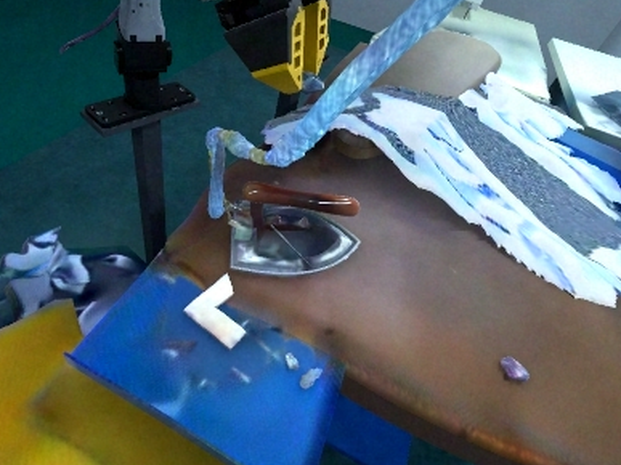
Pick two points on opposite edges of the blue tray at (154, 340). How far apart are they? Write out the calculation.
Real size ~ 28.0 cm
Edge pixels: (114, 304), (325, 440)
Size in the image = sqrt((325 - 114)**2 + (440 - 304)**2) = 251 px
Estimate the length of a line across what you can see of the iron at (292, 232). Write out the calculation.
Real size ~ 11.9 cm
Edge pixels: (286, 277), (298, 190)
Size in the image = sqrt((298 - 286)**2 + (277 - 190)**2) = 88 px
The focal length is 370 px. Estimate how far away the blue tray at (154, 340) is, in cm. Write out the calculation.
Depth = focal length * real size / size in the image = 370 * 28.0 / 251 = 41.3 cm
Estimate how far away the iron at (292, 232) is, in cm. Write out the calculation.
Depth = focal length * real size / size in the image = 370 * 11.9 / 88 = 50.0 cm
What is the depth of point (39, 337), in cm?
42.5
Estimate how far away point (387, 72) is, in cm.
83.3
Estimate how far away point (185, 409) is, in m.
0.38
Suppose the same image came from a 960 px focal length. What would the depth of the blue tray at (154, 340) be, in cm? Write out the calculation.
Depth = focal length * real size / size in the image = 960 * 28.0 / 251 = 107.1 cm
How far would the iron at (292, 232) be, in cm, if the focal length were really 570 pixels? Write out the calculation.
Depth = focal length * real size / size in the image = 570 * 11.9 / 88 = 77.1 cm
